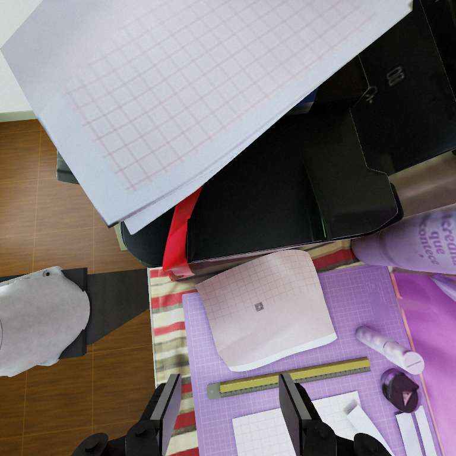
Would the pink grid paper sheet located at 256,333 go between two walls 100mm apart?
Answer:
no
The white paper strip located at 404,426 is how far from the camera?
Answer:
36cm
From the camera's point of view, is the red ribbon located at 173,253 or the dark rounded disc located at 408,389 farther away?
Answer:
the dark rounded disc
